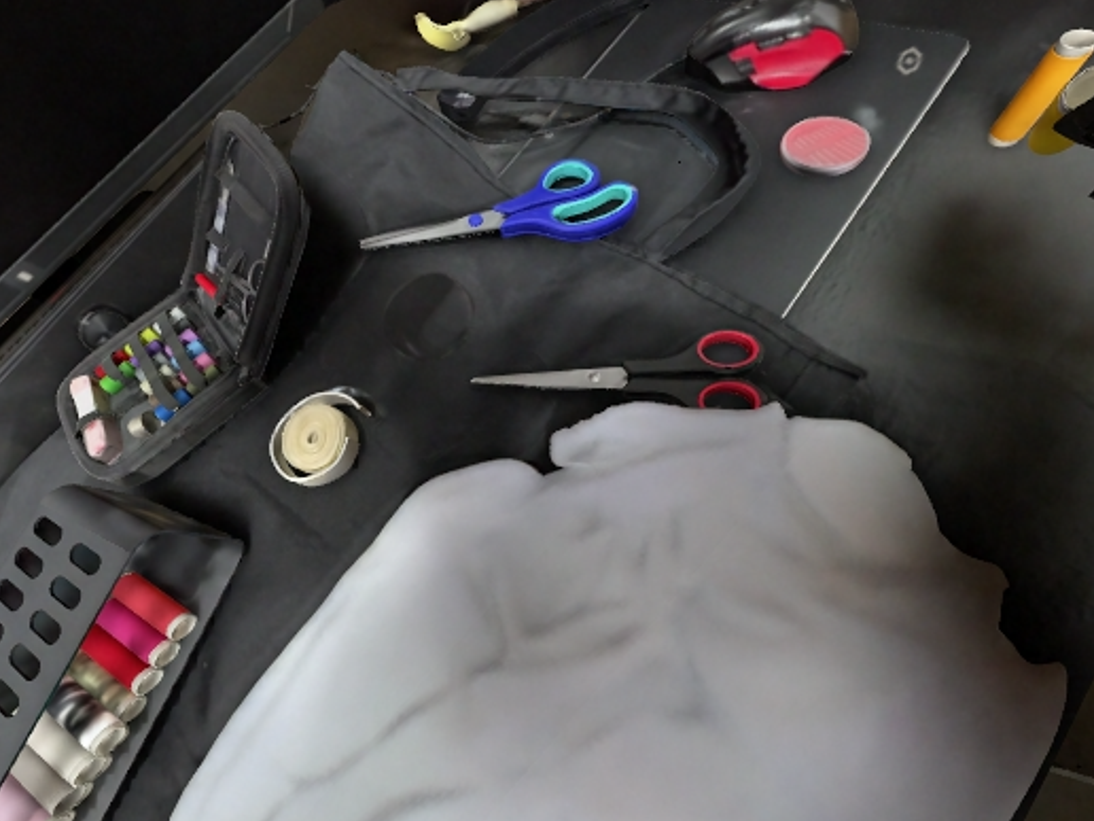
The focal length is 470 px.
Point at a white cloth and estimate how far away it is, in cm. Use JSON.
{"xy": [641, 752], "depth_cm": 20.6}
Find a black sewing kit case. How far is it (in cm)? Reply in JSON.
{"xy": [253, 198], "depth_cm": 31.0}
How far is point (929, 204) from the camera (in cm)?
31.0
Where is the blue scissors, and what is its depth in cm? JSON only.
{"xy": [545, 208], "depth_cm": 34.8}
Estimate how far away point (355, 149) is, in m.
0.364
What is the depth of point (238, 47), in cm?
36.1
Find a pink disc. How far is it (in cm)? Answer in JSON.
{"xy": [810, 155], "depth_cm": 33.0}
